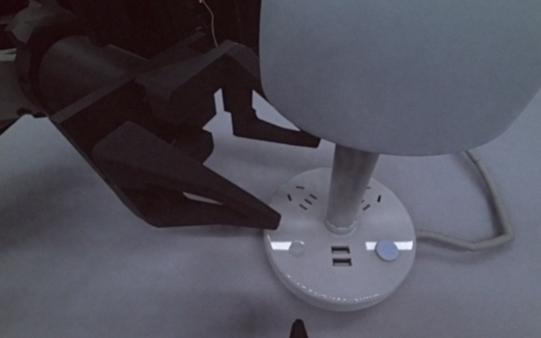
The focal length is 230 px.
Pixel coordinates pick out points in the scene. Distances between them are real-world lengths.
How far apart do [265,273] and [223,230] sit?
0.177 feet

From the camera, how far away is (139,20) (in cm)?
135.8

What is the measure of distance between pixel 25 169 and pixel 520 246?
1.610 ft

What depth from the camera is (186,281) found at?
0.176 metres

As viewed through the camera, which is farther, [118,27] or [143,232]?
[143,232]

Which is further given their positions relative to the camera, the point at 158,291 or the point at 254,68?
the point at 158,291

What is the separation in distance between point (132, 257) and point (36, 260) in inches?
3.10

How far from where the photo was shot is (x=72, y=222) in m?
0.223

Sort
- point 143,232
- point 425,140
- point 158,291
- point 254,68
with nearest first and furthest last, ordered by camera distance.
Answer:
1. point 425,140
2. point 254,68
3. point 158,291
4. point 143,232

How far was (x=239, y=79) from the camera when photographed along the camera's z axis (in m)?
0.157

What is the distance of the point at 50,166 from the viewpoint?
27.7 cm

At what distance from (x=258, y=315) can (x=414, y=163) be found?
214mm

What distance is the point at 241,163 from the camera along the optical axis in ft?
0.841

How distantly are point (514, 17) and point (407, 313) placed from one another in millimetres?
176

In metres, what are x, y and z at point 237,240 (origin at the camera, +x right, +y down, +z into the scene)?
(-0.027, 0.062, 0.195)

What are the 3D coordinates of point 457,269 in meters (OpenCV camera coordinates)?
(0.147, 0.079, 0.160)

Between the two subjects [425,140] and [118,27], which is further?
[118,27]

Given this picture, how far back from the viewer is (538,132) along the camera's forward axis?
0.251 metres

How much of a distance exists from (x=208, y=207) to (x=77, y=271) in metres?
0.147

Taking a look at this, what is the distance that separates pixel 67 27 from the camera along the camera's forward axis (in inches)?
5.91

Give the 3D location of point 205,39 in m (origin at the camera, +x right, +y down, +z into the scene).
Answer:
(-0.041, -0.085, 0.163)

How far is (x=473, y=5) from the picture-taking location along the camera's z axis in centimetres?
3.8

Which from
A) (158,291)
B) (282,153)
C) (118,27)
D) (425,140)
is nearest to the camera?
(425,140)
